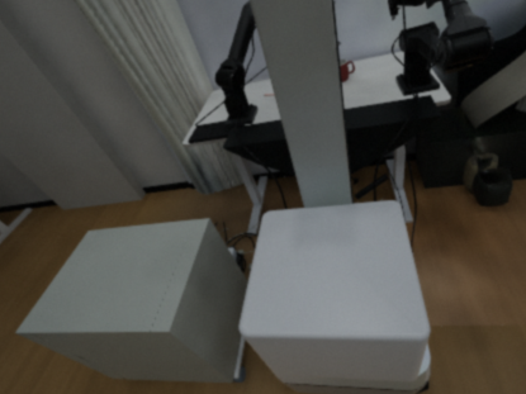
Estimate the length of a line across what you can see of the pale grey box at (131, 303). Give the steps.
True size ≈ 68.7 cm
Endpoints: (129, 380), (134, 225)
Apparent size = √((134 − 129)² + (380 − 225)²) = 155 px
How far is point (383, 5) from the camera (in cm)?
146.0
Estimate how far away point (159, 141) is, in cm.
218.1
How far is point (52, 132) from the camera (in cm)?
208.1
